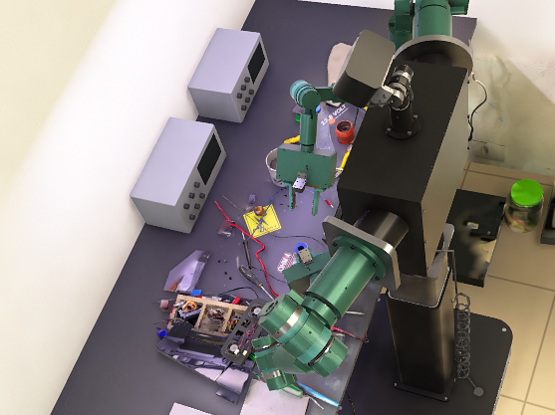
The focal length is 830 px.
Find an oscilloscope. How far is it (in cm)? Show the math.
Pixel: (183, 181)
Edge pixels: (154, 225), (202, 122)
Size in the image = sqrt((202 - 154)**2 + (225 - 122)**2) = 114 px
True size ~ 35.5 cm
Distance from the camera = focal length * true size / size in the image = 830 * 35.5 / 114 = 258.5 cm
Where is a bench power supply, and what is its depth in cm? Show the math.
Pixel: (246, 64)
Edge pixels: (208, 117), (248, 31)
Size in the image = sqrt((248 - 208)**2 + (117 - 31)**2) = 95 px
True size ~ 30.5 cm
Distance from the camera = focal length * true size / size in the image = 830 * 30.5 / 95 = 266.5 cm
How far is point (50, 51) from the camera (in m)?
2.02
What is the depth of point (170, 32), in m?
2.52
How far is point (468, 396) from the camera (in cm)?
253.8
